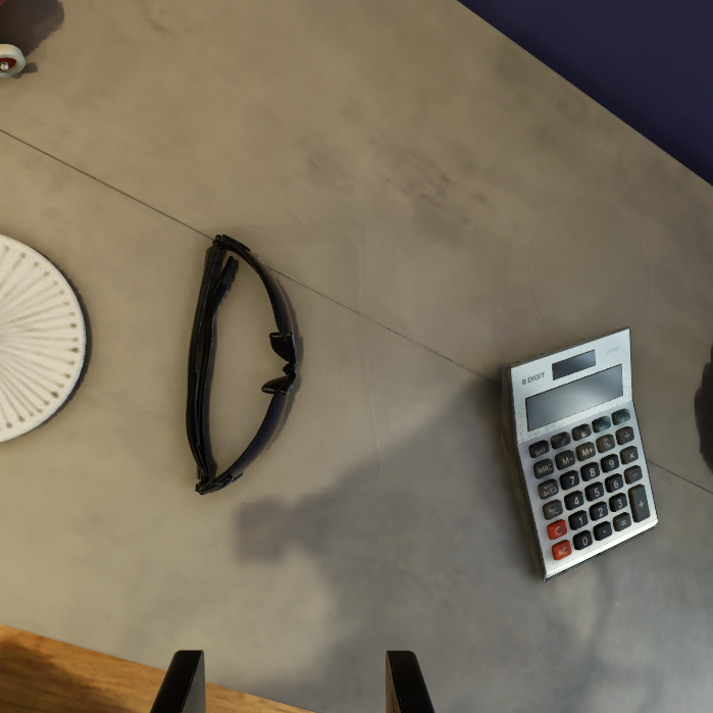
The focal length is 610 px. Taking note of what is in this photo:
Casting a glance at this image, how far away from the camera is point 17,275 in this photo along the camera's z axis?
0.936 ft

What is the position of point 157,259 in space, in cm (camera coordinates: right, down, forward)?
(-10.7, -5.1, 32.1)

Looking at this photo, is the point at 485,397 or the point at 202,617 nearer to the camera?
the point at 202,617

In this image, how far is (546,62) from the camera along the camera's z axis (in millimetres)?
467

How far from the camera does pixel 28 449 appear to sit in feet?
0.94

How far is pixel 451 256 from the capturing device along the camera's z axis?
1.307 feet

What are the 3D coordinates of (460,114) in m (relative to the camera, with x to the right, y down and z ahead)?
(0.066, -0.156, 0.412)

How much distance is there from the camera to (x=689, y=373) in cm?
47.5

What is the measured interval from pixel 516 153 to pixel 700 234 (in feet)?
0.57

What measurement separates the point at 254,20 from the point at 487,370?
0.825 feet

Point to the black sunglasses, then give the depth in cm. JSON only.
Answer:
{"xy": [279, 340], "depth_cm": 31.4}

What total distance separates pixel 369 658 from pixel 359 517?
8.2cm

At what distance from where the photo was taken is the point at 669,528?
17.82 inches

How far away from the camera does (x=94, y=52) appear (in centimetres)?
31.9

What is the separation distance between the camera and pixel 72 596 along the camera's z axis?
0.29 m

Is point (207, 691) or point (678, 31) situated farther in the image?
point (207, 691)

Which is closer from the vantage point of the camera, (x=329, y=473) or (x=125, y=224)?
(x=125, y=224)

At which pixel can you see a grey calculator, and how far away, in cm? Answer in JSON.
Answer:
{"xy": [571, 518], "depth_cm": 39.8}

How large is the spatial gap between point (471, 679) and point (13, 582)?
27.2cm
